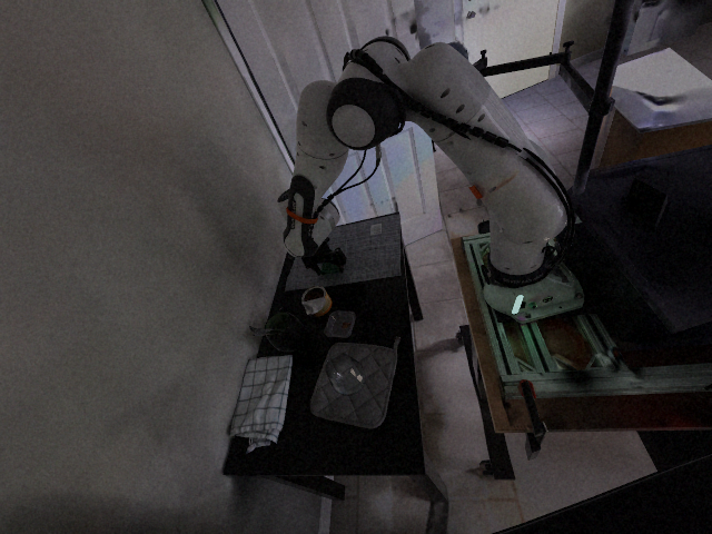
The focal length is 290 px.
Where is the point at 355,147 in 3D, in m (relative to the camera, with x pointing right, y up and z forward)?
(-0.001, 0.192, 0.470)

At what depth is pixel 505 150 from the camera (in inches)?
17.97

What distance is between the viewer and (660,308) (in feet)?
1.809

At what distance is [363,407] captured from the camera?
2.359 feet

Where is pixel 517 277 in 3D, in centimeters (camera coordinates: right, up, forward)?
(36.1, -2.4, 65.1)

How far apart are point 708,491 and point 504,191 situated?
16.97 inches

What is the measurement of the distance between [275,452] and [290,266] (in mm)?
662

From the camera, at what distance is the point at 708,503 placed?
0.372 feet

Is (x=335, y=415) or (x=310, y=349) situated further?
(x=310, y=349)

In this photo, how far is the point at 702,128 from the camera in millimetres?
1350

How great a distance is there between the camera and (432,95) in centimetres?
41.9

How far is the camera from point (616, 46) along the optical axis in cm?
55.8

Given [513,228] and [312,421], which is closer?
[513,228]

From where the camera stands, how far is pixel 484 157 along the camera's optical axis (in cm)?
46.5

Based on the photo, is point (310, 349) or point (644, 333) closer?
point (644, 333)

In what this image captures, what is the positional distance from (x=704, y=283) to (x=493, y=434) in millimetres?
852

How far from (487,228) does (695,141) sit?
4.460 ft
